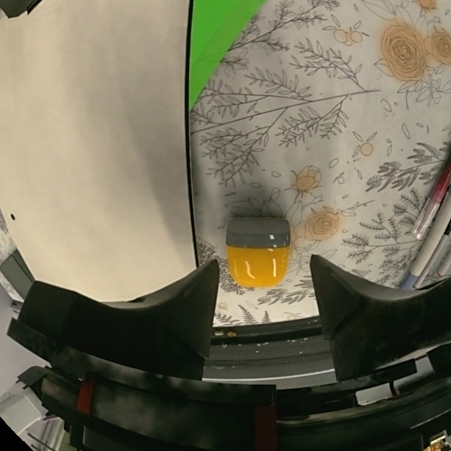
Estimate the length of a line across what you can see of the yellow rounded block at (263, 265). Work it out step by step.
Real span: about 4.2 cm
Endpoints: (228, 265), (287, 266)
Span in pixels = sqrt((287 - 228)^2 + (266 - 265)^2) = 59 px
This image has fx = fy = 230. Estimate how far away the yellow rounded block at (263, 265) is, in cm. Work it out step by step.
Distance = focal length * real span / span in pixels = 230 * 4.2 / 59 = 16.4 cm
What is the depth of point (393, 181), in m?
0.151
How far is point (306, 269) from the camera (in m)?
0.188
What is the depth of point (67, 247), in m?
0.165
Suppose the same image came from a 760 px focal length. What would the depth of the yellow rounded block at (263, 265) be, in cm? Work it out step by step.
Distance = focal length * real span / span in pixels = 760 * 4.2 / 59 = 54.1 cm
